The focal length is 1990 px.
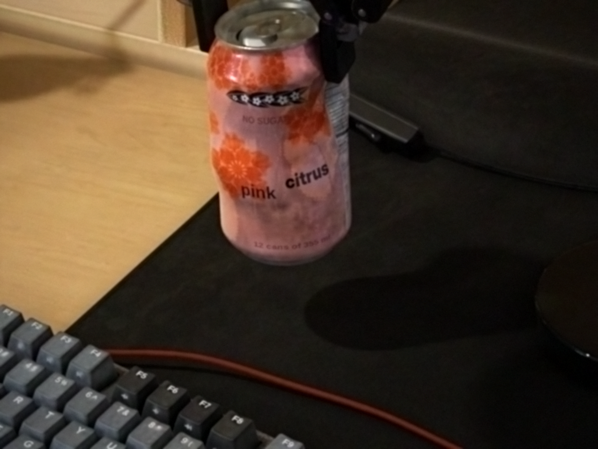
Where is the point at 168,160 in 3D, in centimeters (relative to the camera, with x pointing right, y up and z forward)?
(-7.7, 3.8, 118.1)

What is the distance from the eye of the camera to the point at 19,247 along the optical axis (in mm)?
1100

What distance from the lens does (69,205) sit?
113.8 centimetres

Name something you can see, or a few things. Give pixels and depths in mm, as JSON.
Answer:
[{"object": "red mouse cable", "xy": [400, 422], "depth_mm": 959}, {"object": "black desk lamp cord", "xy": [452, 153], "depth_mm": 1163}, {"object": "pink soda can", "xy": [276, 218], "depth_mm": 963}]

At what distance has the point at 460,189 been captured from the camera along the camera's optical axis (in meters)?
1.146

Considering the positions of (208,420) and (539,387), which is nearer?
(208,420)

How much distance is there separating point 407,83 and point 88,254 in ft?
0.770

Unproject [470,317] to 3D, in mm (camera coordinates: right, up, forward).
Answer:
(90, -49, 1040)

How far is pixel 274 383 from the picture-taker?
99.1cm

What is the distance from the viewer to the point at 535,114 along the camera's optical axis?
117.6cm

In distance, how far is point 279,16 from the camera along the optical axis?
0.955m

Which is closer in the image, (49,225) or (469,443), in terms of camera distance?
(469,443)

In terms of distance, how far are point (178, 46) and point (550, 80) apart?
0.238 metres

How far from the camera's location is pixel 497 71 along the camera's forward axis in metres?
1.202

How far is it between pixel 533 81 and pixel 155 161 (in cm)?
23.1

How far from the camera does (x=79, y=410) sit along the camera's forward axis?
0.915 metres

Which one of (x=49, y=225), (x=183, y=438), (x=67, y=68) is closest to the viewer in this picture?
(x=183, y=438)
